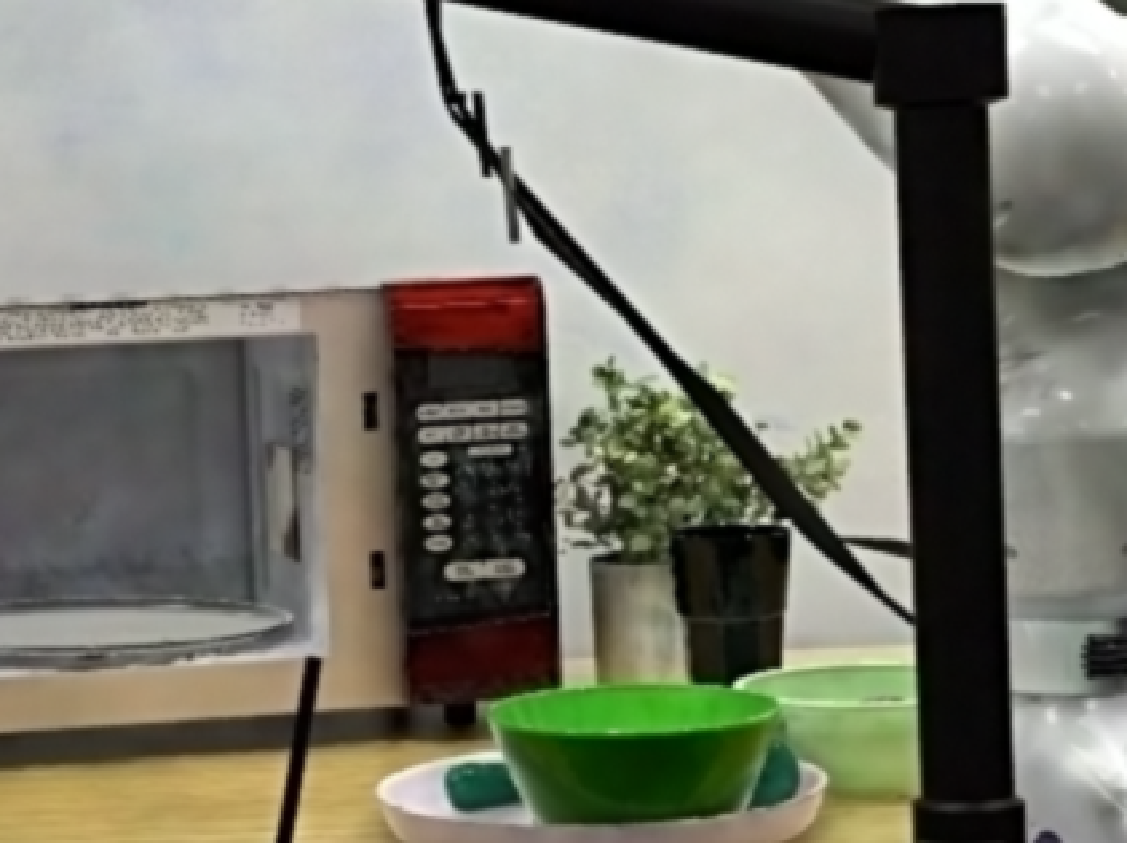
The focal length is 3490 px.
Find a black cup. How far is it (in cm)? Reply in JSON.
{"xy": [748, 579], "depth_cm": 213.4}
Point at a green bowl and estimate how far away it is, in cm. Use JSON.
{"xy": [686, 739], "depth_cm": 178.8}
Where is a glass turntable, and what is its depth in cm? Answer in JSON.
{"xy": [62, 632], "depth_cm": 233.8}
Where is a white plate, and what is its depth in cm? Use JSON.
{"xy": [405, 796], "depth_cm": 196.8}
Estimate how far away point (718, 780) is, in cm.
180.7
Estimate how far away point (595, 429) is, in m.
2.416
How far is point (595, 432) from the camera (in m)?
2.416
